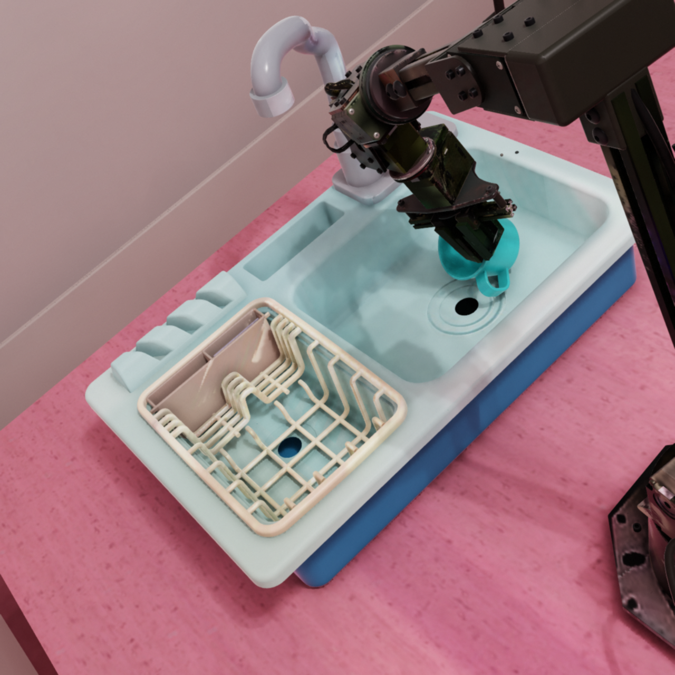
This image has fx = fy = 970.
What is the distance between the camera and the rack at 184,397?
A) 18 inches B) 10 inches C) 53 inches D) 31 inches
D)
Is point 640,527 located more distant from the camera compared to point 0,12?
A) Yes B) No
B)
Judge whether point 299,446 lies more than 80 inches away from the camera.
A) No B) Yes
A)
